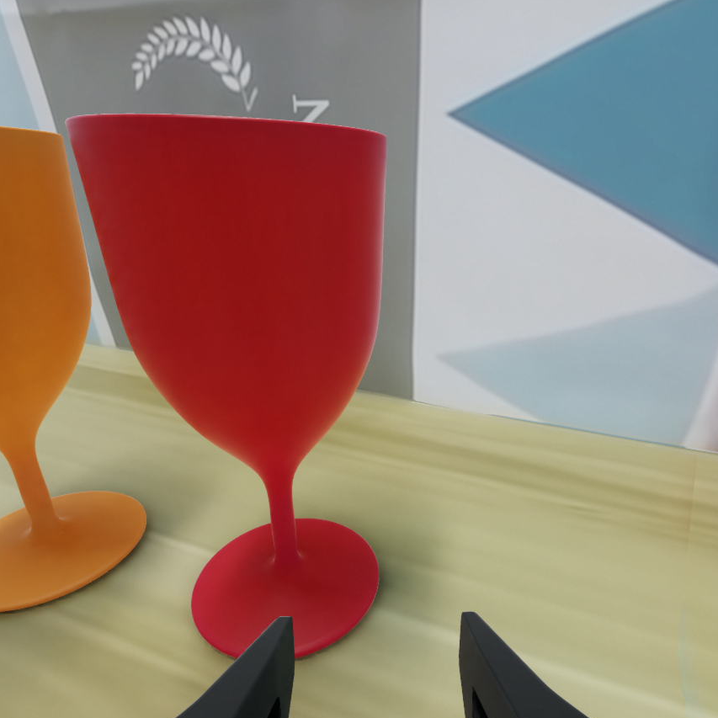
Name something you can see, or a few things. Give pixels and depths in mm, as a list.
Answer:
- red wine glass (204, 269): 118 mm

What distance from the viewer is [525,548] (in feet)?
0.69

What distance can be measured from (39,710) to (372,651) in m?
0.11

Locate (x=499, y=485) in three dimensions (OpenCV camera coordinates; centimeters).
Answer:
(8.0, 7.2, 25.9)

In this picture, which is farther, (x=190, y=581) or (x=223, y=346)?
(x=190, y=581)

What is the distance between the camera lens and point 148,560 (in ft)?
0.72

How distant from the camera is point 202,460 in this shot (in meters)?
0.30

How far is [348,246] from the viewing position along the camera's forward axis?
0.421 feet

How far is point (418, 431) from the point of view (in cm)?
32.0

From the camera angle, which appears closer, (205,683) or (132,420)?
(205,683)

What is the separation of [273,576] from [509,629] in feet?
0.31

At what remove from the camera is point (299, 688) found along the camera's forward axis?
158 mm

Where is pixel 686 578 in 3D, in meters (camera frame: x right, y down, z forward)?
(0.144, 0.096, 0.188)

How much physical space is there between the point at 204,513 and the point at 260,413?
0.14 meters

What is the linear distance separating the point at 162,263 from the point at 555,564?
0.636 feet

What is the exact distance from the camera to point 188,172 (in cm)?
11.0

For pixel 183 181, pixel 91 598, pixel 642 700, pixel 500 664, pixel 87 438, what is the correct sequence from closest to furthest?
pixel 500 664
pixel 183 181
pixel 642 700
pixel 91 598
pixel 87 438

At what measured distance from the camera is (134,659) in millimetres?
174
